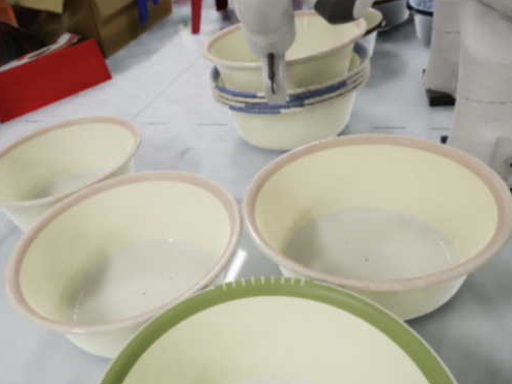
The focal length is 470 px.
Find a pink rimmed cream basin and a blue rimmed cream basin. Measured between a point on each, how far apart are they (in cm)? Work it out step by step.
Pink rimmed cream basin: pixel (367, 190), depth ~ 83.7 cm
Blue rimmed cream basin: pixel (288, 125), depth ~ 101.0 cm
Gap across the image ~ 17.2 cm
Depth gap = 101.0 - 83.7 = 17.3 cm
Straight-line distance = sqrt(gap across the image**2 + depth gap**2) = sqrt(17.2**2 + 17.3**2) = 24.4 cm
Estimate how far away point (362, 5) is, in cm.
68.0
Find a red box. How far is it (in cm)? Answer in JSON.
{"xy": [3, 88], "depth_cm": 159.1}
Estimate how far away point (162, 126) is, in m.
1.327
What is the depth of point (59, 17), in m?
1.961
